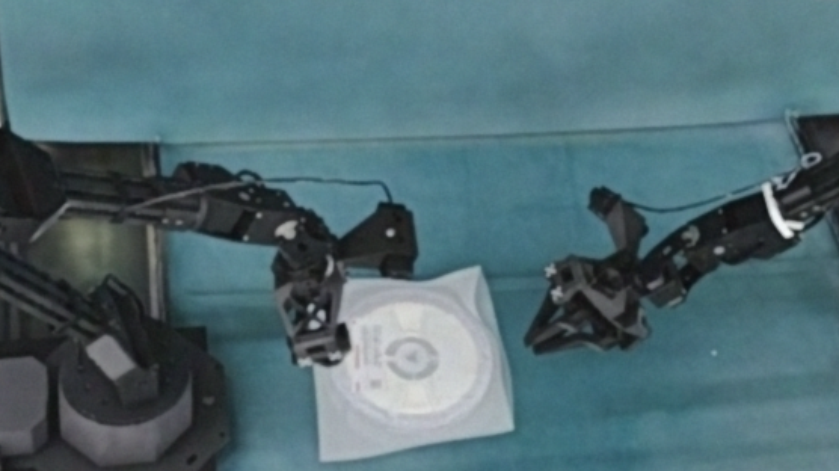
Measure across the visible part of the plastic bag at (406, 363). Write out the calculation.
Real span ~ 21.5 cm
Edges: (314, 373), (505, 353)
Apparent span = sqrt((505 - 314)**2 + (373 - 353)**2) = 192 px
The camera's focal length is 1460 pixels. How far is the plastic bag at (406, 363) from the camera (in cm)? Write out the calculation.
Depth = focal length * real span / apparent span = 1460 * 21.5 / 192 = 163.5 cm
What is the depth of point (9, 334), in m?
1.550
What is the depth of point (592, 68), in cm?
186.8
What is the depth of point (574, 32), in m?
1.811
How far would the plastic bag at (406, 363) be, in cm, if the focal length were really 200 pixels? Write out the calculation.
Depth = focal length * real span / apparent span = 200 * 21.5 / 192 = 22.4 cm
